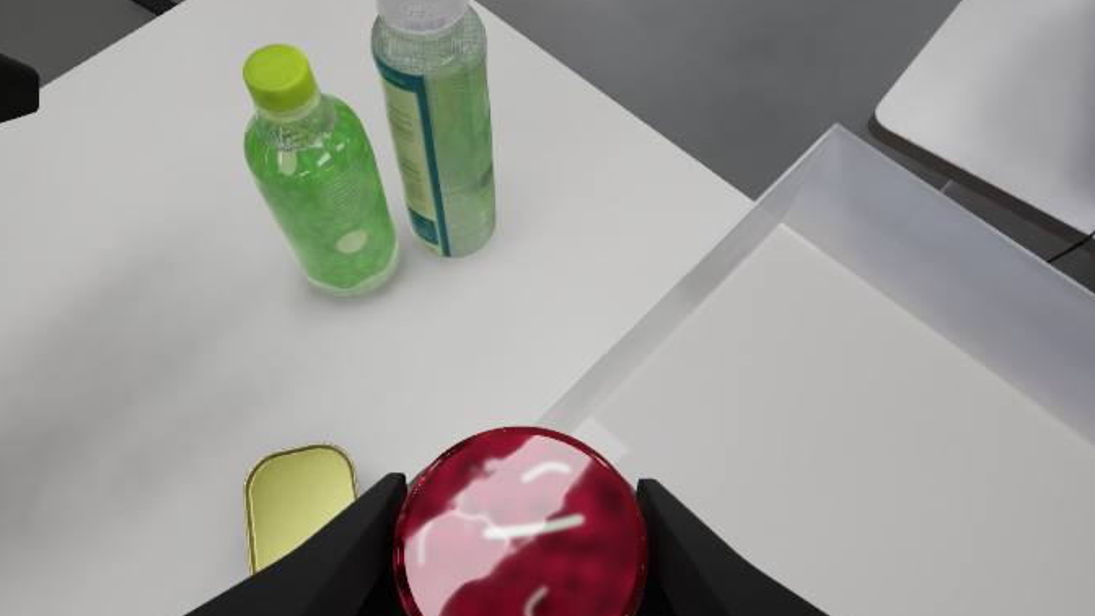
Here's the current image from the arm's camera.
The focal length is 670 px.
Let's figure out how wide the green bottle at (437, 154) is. 5.3 cm.
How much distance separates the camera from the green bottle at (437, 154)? 34.7 cm.
